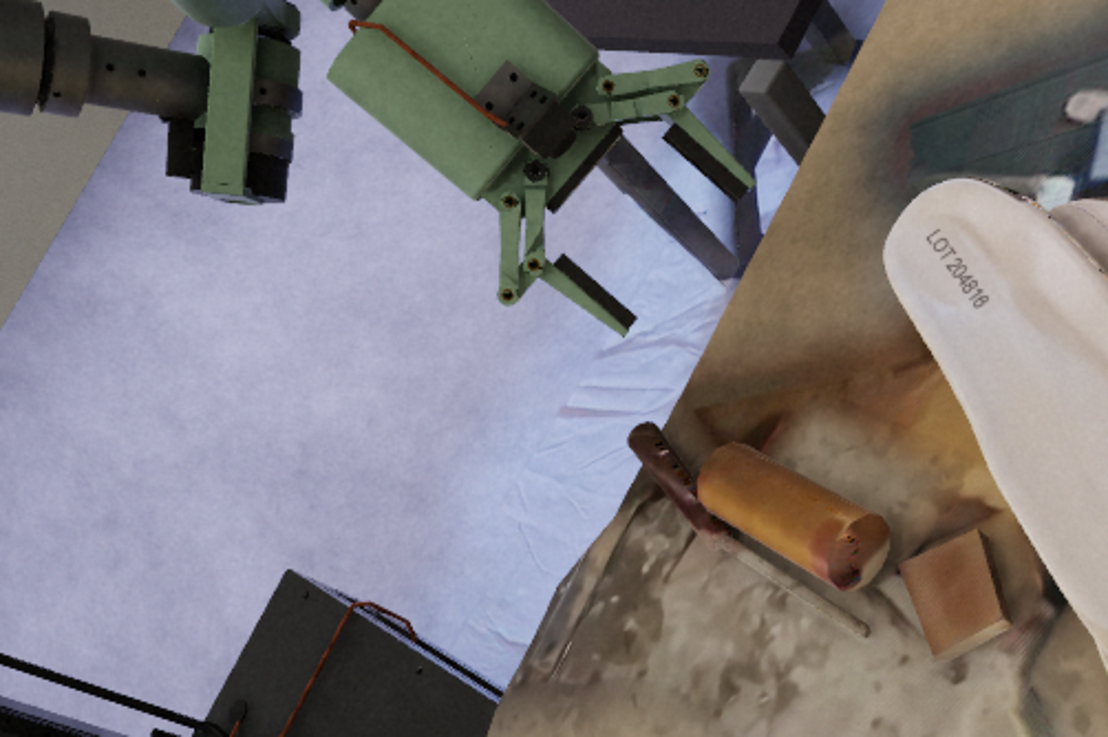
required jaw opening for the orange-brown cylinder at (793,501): 42 mm.
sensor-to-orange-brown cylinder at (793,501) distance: 706 mm.
